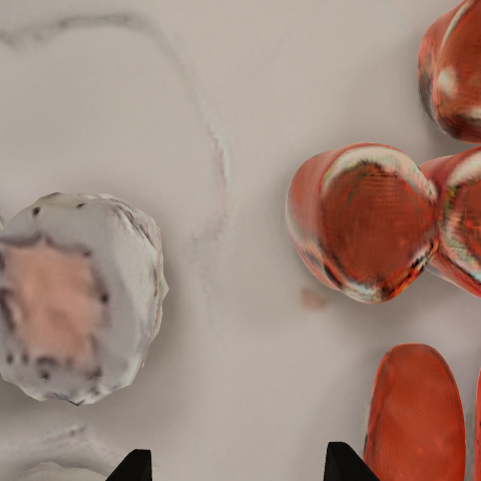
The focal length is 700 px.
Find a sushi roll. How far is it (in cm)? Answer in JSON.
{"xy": [89, 275], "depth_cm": 14.5}
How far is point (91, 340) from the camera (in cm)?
14.6
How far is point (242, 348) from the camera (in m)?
0.187
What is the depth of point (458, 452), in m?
0.166
